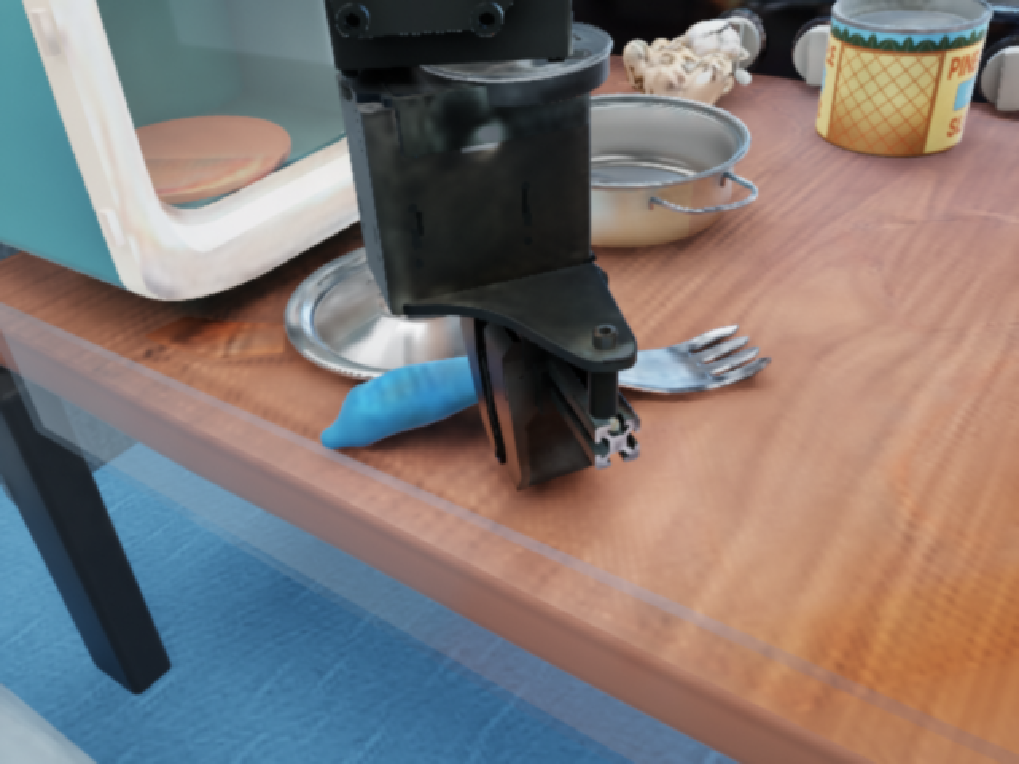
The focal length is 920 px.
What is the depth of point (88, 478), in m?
0.377
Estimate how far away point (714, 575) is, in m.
0.220
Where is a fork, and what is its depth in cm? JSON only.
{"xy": [452, 382], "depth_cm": 25.8}
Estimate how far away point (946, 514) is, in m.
0.232
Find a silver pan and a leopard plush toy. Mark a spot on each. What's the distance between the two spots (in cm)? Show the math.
Silver pan: pixel (640, 148), depth ≈ 41.7 cm
Leopard plush toy: pixel (704, 45), depth ≈ 46.9 cm
Difference in the image plane ≈ 7.7 cm
Depth difference = 46.9 - 41.7 = 5.2 cm
Distance = √(difference in the image plane² + depth difference²) = √(7.7² + 5.2²) = 9.3 cm
